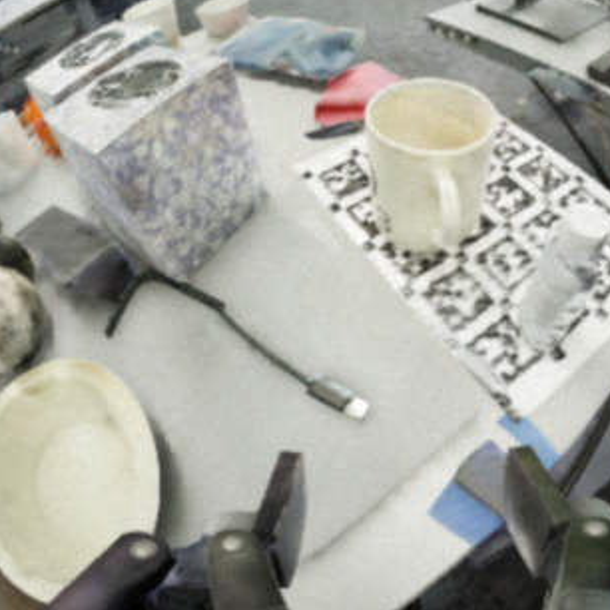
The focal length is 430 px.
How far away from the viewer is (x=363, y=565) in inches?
8.04

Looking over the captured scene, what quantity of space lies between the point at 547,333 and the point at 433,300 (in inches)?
3.15

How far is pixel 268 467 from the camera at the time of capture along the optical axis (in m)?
0.235

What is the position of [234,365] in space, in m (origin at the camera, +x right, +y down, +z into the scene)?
(-0.046, 0.040, 0.273)

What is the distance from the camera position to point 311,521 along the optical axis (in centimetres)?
21.4

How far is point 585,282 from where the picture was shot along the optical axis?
0.178 m

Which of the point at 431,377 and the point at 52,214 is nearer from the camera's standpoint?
the point at 431,377

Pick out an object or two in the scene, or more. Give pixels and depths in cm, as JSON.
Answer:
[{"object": "cream dish", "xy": [46, 485], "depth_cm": 24.8}, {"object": "floral tissue box", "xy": [142, 140], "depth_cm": 22.4}, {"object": "white mug", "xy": [0, 166], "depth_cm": 40.8}, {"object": "cream mug", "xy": [409, 174], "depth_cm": 23.5}, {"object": "small bottle", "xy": [553, 311], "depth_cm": 20.1}]

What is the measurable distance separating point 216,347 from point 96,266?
104 millimetres

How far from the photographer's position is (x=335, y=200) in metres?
0.337

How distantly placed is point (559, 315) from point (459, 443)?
92 mm

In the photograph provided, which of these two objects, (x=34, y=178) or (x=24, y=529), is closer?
(x=24, y=529)

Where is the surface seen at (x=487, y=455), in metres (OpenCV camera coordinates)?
(0.095, 0.086, 0.211)

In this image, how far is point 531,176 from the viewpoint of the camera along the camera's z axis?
1.024 ft

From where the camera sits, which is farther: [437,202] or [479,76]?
[479,76]

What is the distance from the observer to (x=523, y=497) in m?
0.093

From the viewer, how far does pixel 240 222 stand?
33.0 cm
